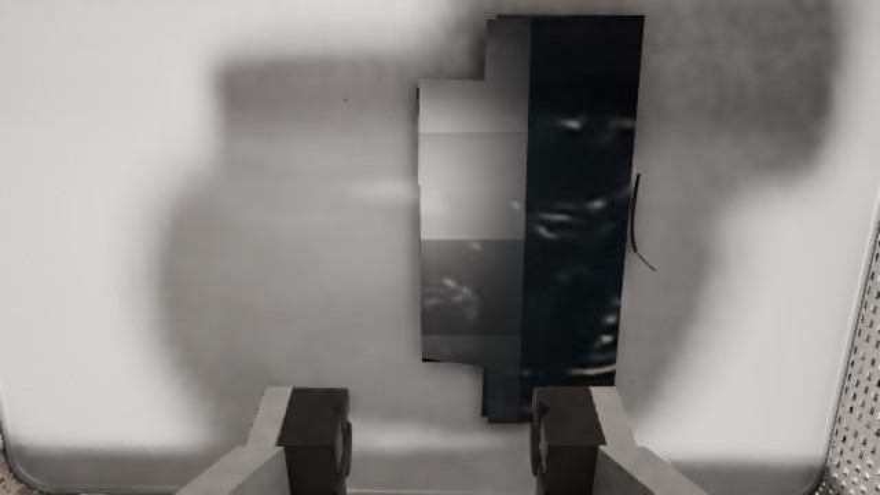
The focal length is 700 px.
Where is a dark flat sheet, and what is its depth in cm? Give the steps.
Location: (560, 158)
Endpoints: (500, 423), (534, 15)
Apparent span = sqrt((534 - 500)^2 + (423 - 15)^2) = 409 px
Actual span: about 15.3 cm
Distance = focal length * actual span / apparent span = 700 * 15.3 / 409 = 26.2 cm
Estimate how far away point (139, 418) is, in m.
0.284
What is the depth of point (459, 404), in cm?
28.2
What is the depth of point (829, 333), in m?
0.273
